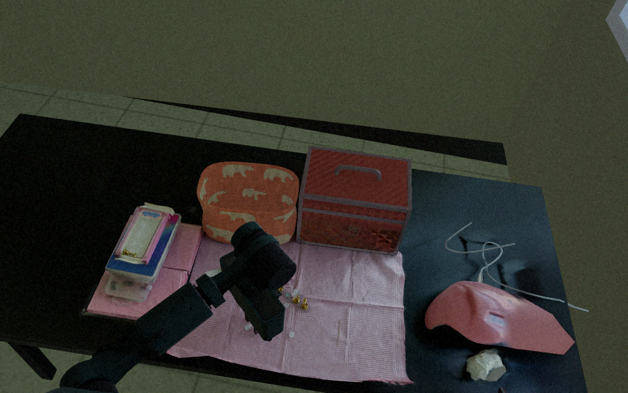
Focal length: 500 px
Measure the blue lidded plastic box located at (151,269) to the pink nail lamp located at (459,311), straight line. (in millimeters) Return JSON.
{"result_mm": 606}
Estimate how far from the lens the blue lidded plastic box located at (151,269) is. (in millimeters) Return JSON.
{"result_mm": 981}
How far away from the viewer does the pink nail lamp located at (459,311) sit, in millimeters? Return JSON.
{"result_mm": 956}
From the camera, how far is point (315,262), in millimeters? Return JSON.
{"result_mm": 1090}
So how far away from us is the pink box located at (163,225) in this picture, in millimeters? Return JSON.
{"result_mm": 1038}
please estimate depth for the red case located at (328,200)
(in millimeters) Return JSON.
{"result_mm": 1002}
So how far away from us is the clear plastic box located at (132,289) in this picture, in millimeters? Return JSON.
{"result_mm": 986}
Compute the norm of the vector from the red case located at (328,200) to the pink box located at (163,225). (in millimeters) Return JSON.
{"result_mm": 349}
